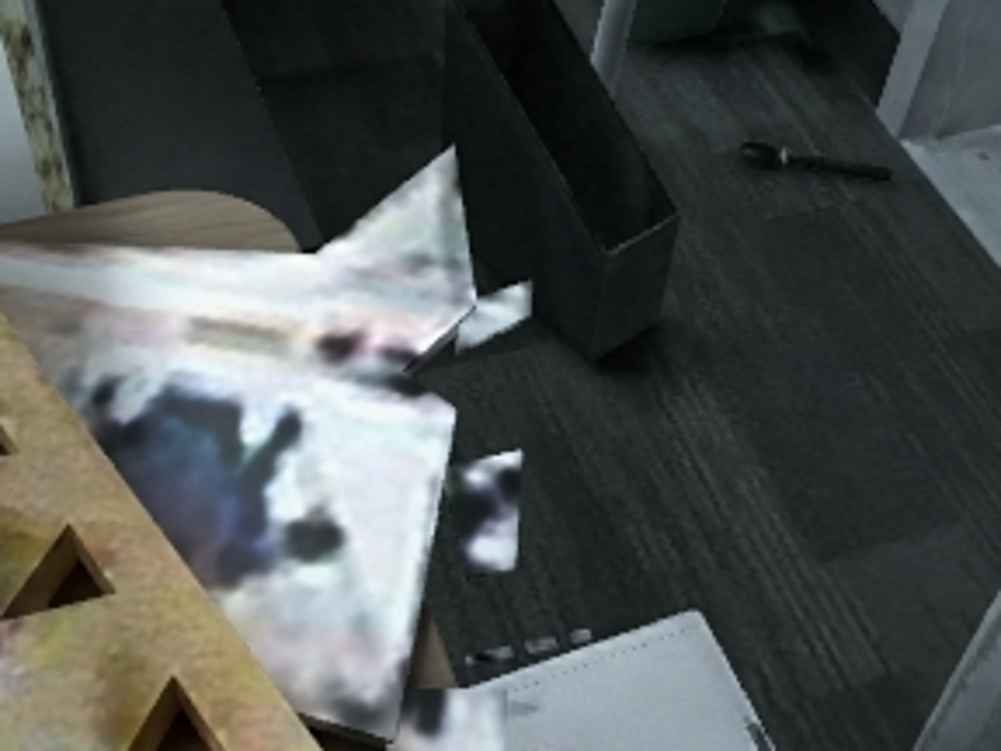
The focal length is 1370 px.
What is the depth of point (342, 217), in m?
1.459
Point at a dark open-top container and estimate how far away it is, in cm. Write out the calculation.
Location: (575, 186)
Edges: (444, 10), (636, 333)
Size in pixels = √((636 - 444)² + (333 - 10)²) = 376 px
Actual size ≈ 36.2 cm
Distance = focal length × actual size / size in pixels = 1370 × 36.2 / 376 = 131.9 cm
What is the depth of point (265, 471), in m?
0.378
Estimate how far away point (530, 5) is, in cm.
131.1
